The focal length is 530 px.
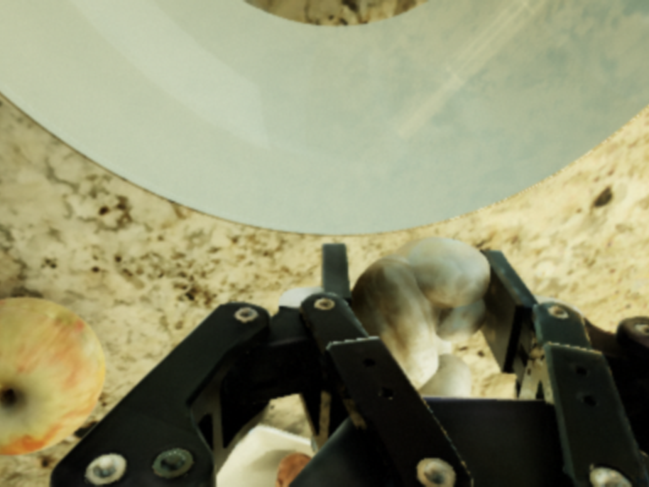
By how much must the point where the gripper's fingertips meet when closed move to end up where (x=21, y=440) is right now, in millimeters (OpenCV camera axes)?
(-180, 90, 94)

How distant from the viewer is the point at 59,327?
0.918ft

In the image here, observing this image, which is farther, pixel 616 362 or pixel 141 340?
pixel 141 340

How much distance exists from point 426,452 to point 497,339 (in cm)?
7.7

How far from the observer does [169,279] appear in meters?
0.33

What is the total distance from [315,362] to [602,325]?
420mm

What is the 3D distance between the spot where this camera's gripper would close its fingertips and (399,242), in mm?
180

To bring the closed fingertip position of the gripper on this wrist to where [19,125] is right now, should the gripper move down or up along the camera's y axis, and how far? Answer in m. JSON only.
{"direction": "up", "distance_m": 0.065}

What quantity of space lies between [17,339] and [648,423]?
267 millimetres

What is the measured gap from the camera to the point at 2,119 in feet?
0.82

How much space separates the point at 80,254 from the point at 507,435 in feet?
0.89

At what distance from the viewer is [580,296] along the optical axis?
0.43m

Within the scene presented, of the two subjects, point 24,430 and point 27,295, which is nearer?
point 24,430

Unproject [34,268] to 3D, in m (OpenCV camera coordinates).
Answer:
(-0.163, 0.014, 0.300)

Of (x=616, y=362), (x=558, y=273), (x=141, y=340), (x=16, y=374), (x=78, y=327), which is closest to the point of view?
(x=616, y=362)

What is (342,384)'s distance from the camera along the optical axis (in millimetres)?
96

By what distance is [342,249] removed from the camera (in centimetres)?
16.3

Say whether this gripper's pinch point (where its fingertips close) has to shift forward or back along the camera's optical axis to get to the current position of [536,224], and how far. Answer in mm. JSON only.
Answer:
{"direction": "forward", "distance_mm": 199}

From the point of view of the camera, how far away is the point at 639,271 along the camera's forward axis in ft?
1.42

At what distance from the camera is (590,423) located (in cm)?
8.7

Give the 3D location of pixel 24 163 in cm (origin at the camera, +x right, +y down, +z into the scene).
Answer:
(-14.9, -4.0, 26.5)

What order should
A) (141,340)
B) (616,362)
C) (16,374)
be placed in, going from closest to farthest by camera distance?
(616,362) → (16,374) → (141,340)

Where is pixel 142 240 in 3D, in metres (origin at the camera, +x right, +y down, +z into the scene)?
(-0.104, -0.001, 0.307)

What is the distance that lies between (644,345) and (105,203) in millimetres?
258

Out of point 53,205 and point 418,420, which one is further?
point 53,205

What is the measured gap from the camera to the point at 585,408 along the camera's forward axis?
0.296 feet
